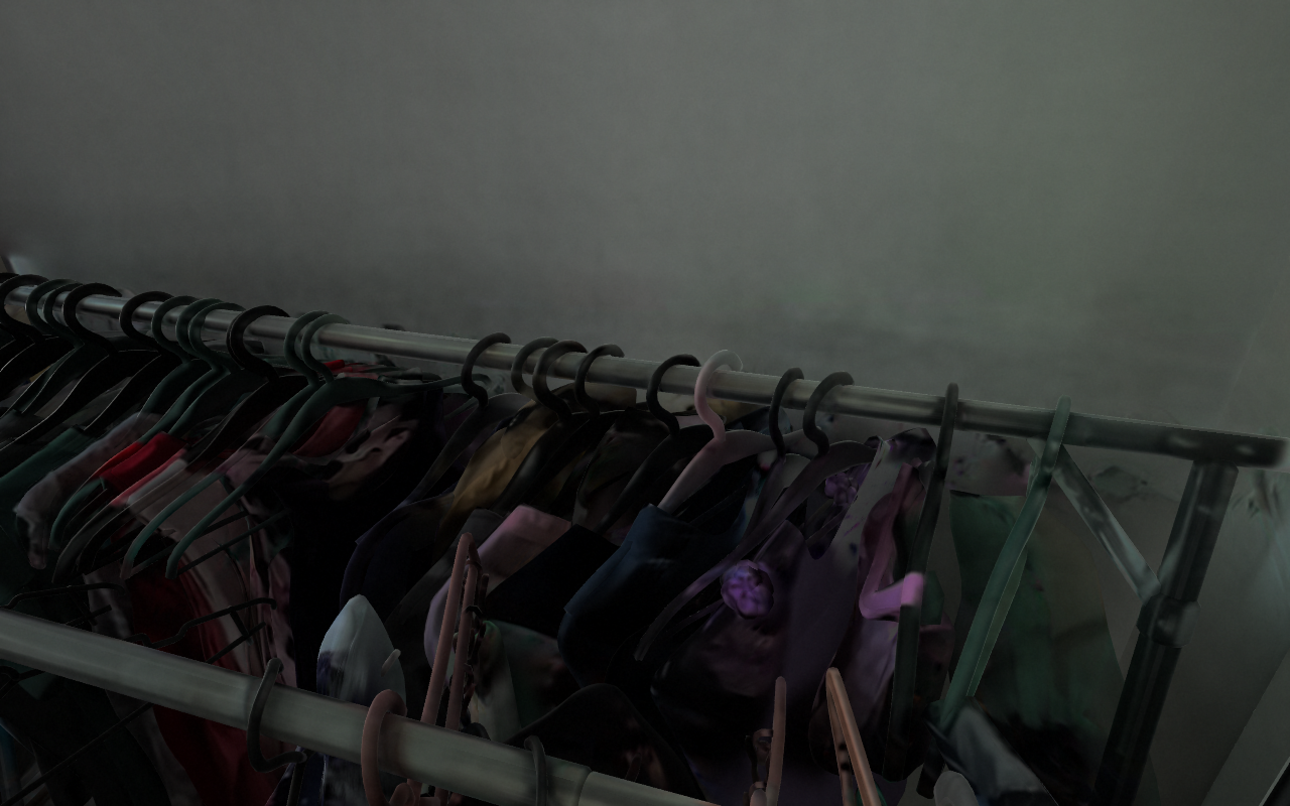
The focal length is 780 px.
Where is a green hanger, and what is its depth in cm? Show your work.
Pixel: (1015, 545)
Edges: (958, 705), (1071, 398)
Size in the image = sqrt((1071 - 958)**2 + (705 - 398)**2) = 327 px
Actual size ~ 21.7 cm
Distance = focal length * actual size / size in the image = 780 * 21.7 / 327 = 51.8 cm
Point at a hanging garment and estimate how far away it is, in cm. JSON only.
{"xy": [376, 487], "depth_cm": 78.1}
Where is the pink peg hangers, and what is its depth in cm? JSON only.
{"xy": [491, 692], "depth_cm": 56.1}
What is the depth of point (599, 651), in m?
0.588
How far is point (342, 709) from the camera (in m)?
0.345
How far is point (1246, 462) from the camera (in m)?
0.510
